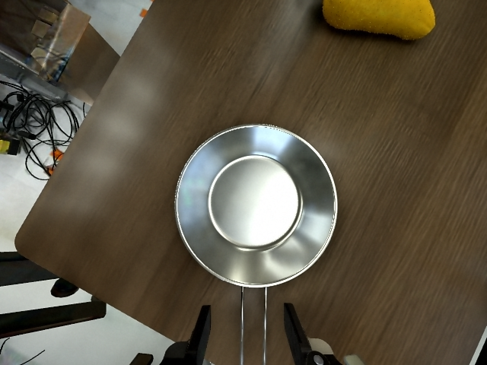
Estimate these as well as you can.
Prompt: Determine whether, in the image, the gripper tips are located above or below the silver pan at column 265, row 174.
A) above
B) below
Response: B

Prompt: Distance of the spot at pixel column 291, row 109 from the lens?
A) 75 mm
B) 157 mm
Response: B

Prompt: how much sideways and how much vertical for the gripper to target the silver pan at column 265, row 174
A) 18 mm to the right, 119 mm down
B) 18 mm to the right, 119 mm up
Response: B

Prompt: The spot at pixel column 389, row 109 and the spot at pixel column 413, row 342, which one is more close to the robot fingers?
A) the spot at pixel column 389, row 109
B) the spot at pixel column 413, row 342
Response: B

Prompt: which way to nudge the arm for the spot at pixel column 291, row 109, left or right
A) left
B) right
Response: B

